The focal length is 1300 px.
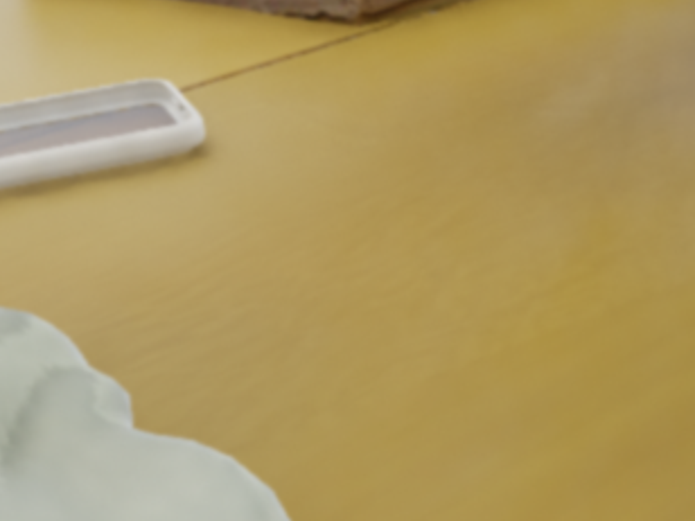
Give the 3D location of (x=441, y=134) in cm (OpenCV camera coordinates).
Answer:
(3.0, -4.0, 42.4)

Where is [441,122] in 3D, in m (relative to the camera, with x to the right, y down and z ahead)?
(0.030, -0.045, 0.436)

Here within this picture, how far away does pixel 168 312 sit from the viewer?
0.311m

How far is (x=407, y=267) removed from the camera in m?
0.324

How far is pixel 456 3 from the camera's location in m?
0.611

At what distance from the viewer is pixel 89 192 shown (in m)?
0.403

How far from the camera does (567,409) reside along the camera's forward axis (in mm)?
251

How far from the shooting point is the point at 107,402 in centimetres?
19.0

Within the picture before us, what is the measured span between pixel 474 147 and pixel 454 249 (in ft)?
0.272

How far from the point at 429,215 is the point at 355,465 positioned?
0.425 ft

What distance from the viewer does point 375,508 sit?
0.224 meters

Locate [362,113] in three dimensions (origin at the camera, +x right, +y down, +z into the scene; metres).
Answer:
(0.005, -0.051, 0.455)

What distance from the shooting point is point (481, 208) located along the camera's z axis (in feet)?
1.171

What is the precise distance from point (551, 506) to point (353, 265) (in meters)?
0.119

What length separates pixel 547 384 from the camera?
0.261 m

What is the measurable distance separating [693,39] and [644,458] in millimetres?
304

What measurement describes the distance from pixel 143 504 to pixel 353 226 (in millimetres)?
200
